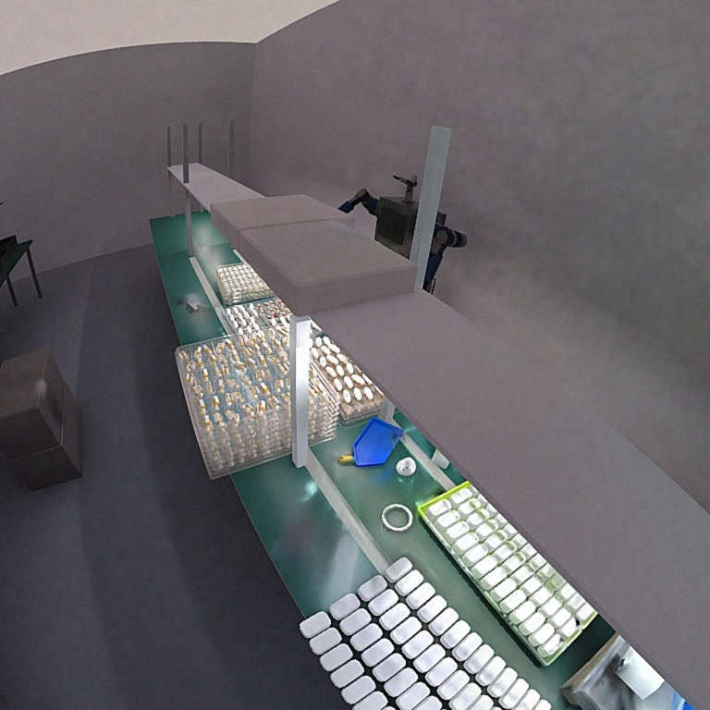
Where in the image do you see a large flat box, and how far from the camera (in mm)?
[308, 248], 917 mm

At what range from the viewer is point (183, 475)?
1.80m

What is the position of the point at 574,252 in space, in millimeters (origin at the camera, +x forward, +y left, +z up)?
(1475, -1068, 497)

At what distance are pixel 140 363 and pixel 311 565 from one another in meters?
2.36

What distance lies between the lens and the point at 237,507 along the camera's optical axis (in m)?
1.71

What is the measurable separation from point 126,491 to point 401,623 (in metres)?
1.67

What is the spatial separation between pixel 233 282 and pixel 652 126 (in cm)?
227.2

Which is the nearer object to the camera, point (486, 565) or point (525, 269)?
point (486, 565)

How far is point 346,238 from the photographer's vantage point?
39.69 inches

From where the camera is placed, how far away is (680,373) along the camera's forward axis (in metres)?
1.13

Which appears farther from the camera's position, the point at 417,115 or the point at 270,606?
the point at 417,115

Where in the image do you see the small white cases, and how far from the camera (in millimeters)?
[452, 526], 943 millimeters

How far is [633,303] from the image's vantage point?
50.22 inches

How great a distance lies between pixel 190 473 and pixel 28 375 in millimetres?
1134

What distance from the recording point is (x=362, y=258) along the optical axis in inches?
35.02

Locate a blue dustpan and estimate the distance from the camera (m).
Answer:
[373, 439], 1.243 m

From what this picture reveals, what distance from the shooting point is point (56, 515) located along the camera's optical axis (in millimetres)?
1385

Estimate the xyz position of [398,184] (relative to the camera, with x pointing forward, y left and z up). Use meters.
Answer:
(2.388, -0.318, 1.234)

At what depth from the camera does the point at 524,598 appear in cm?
74.7

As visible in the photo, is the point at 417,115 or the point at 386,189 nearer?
the point at 417,115
